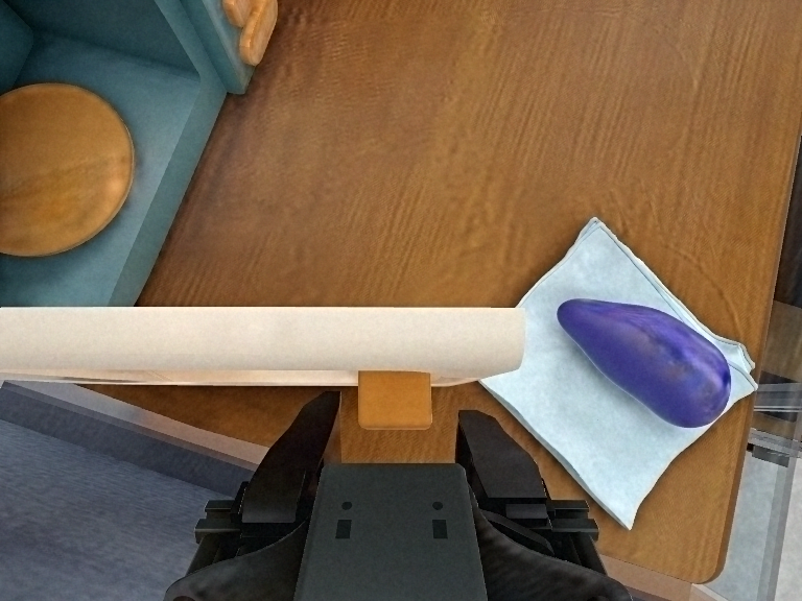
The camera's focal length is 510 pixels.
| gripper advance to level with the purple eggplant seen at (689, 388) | 1.2 in |
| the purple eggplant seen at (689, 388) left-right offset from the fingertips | right by 4.5 in |
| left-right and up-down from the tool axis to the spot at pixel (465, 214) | right by 1.4 in, then up by 2.0 in |
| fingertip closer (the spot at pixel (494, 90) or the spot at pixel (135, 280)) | the spot at pixel (135, 280) |
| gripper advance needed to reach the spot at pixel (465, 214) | 4.7 in |
